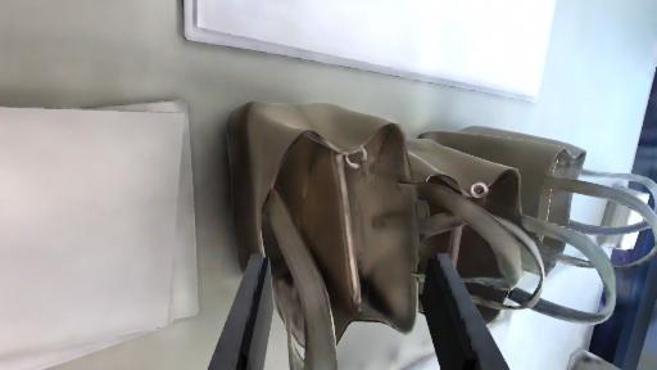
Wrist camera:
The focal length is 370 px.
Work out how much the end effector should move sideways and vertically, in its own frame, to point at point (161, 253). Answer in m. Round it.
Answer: 0.20 metres to the left and 0.17 metres down
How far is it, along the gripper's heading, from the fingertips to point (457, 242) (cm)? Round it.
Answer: 30 centimetres
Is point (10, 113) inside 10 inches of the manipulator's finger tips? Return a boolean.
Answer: false
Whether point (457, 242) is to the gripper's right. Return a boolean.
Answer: true
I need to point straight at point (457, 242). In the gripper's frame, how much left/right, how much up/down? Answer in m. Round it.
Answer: 0.17 metres to the right and 0.21 metres down
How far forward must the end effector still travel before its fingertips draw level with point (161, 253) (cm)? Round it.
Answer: 22 centimetres
